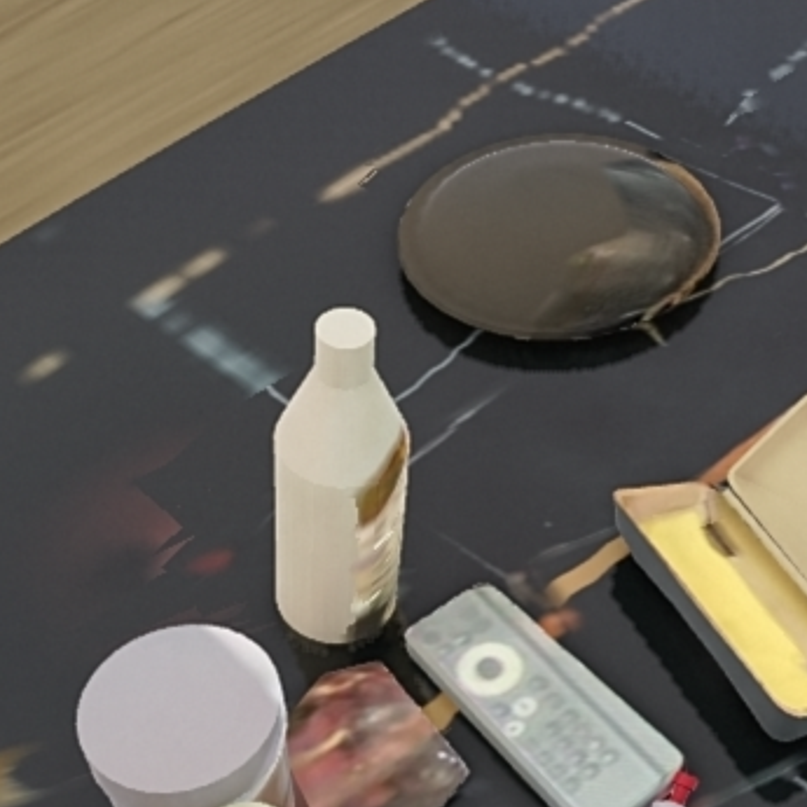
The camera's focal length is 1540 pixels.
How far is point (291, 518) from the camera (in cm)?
74.4
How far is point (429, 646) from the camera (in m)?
0.784
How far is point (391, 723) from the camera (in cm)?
75.5
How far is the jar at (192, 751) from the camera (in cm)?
66.8
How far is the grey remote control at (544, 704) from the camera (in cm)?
79.6
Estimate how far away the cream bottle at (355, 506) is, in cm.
75.8
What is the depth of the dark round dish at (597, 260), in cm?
97.6
